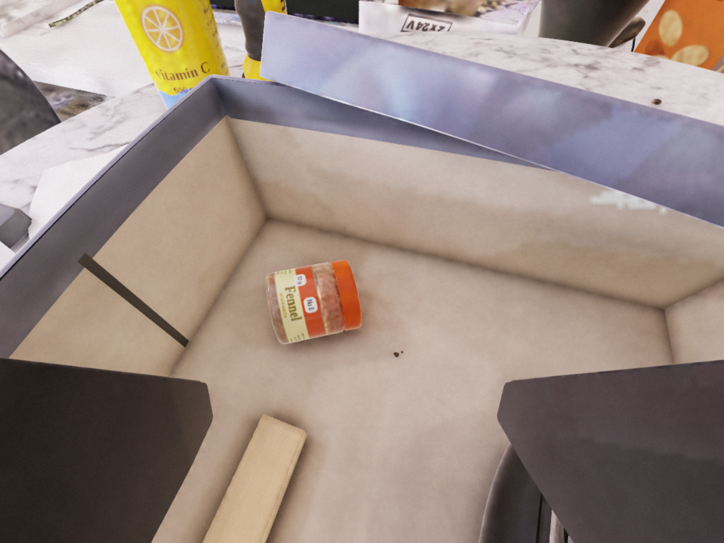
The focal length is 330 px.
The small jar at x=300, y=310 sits 7.2 inches from the camera.
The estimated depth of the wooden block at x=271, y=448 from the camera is 6.5 inches.
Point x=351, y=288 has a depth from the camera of 7.4 inches.
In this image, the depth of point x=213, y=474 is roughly 6.7 inches.
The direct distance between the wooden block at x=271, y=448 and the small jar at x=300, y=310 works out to 2.9 inches.
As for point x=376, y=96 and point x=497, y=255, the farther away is point x=497, y=255.
